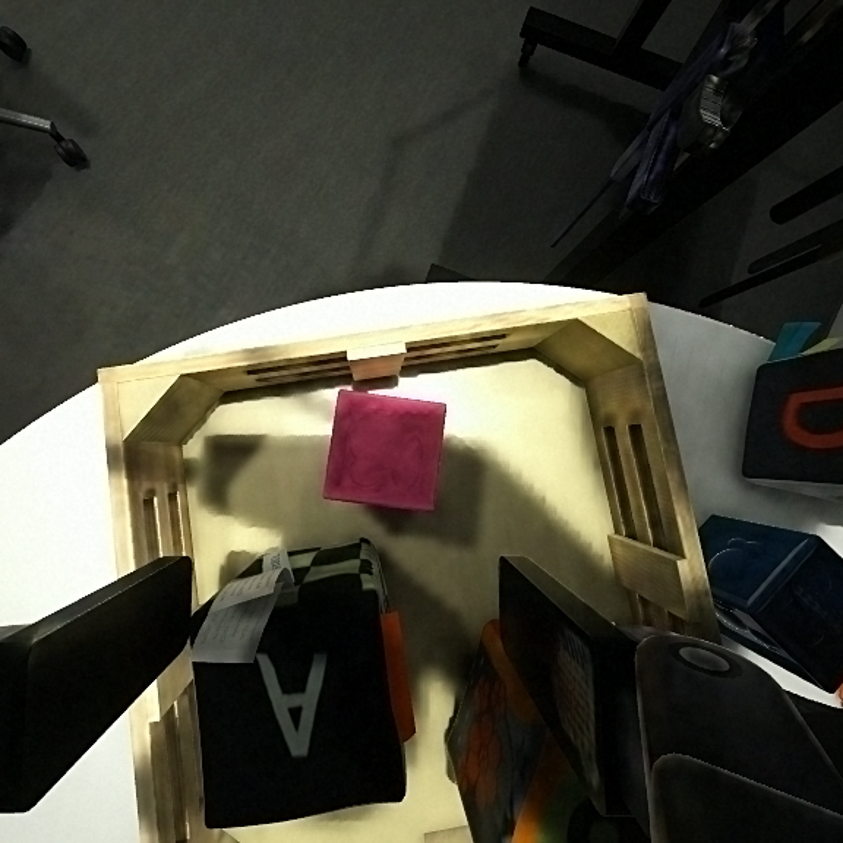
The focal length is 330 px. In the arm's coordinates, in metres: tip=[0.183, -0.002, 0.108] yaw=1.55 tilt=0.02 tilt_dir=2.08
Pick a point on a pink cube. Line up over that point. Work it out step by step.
Pink cube: pixel (378, 467)
Where the gripper would land: (363, 504)
Offset right in the picture ≈ 0.009 m
Offset up in the picture ≈ 0.026 m
Picture right, in the arm's axes = (cos(yaw), sin(yaw)) = (cos(1.55), sin(1.55)) = (0.021, 1.000)
Picture up, in the arm's axes = (-sin(yaw), cos(yaw)) = (-1.000, 0.021)
Move = offset right × picture right + offset up × picture up = 0.009 × (0.021, 1.000) + 0.026 × (-1.000, 0.021) = (-0.026, 0.010) m
New position = tip + move = (0.183, -0.002) + (-0.026, 0.010) = (0.157, 0.008) m
Length of the move = √((-0.026)² + 0.010²) = 0.028 m
Lined up to begin with (within 0.02 m)? 0.028 ≥ 0.02, so no
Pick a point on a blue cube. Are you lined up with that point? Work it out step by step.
Blue cube: pixel (786, 612)
Where the gripper would land: (363, 504)
Offset right in the picture ≈ 0.211 m
Offset up in the picture ≈ -0.046 m
Picture right, in the arm's axes = (cos(yaw), sin(yaw)) = (cos(1.55), sin(1.55)) = (0.021, 1.000)
Picture up, in the arm's axes = (-sin(yaw), cos(yaw)) = (-1.000, 0.021)
Move = offset right × picture right + offset up × picture up = 0.211 × (0.021, 1.000) + (-0.046) × (-1.000, 0.021) = (0.050, 0.210) m
New position = tip + move = (0.183, -0.002) + (0.050, 0.210) = (0.233, 0.208) m
Length of the move = √(0.050² + 0.210²) = 0.216 m
Lined up (within 0.02 m)? 0.216 ≥ 0.02, so no
